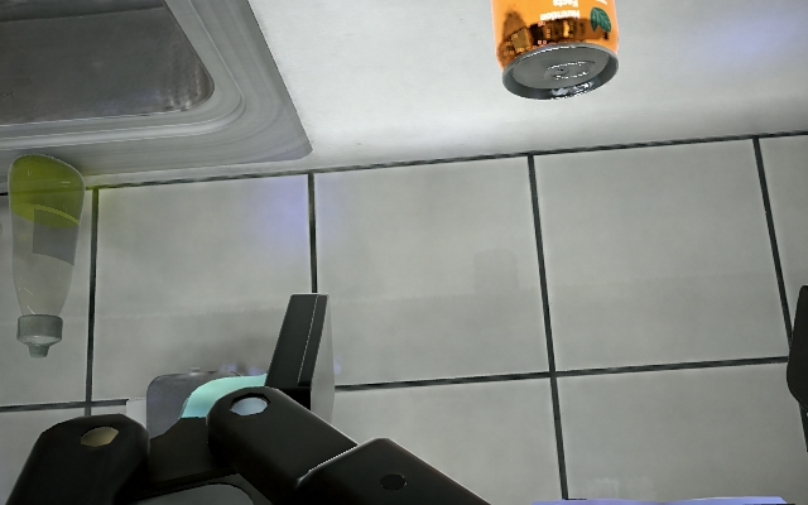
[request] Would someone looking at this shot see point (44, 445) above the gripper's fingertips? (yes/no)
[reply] no
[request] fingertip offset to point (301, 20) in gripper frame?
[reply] left by 9.2 centimeters, up by 1.3 centimeters, forward by 40.4 centimeters
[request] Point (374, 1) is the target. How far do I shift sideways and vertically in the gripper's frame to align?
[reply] left by 4.5 centimeters, up by 2.5 centimeters
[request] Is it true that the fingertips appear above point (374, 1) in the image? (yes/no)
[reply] no
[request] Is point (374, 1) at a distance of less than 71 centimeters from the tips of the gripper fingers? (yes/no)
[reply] yes
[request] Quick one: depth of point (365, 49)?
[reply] 58.5 centimeters
